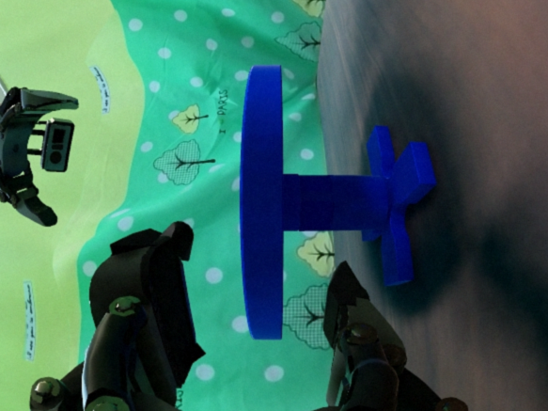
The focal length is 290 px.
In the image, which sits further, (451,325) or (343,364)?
(451,325)

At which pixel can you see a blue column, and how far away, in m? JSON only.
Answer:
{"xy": [354, 198], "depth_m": 0.200}

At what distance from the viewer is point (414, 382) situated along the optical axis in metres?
0.062

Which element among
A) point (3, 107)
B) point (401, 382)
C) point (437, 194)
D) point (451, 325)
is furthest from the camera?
point (3, 107)

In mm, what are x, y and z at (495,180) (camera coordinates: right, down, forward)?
(97, -11, 101)

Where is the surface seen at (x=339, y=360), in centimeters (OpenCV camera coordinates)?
(1.7, 4.1, 6.9)

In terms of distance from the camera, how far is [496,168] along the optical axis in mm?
100

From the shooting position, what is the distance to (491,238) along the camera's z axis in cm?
10.4

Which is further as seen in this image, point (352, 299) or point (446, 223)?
point (446, 223)

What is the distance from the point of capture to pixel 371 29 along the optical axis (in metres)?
0.244

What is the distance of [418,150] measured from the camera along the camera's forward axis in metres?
0.163

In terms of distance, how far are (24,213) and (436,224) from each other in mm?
347

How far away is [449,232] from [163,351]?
14.9cm

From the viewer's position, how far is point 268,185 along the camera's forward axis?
0.121 metres

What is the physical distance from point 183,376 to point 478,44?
19.5 cm

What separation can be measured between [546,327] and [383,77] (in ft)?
0.757

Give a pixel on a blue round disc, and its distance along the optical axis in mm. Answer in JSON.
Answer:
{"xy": [276, 200], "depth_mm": 121}

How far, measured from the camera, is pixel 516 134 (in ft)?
0.279

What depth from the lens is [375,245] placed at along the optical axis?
26.9 cm
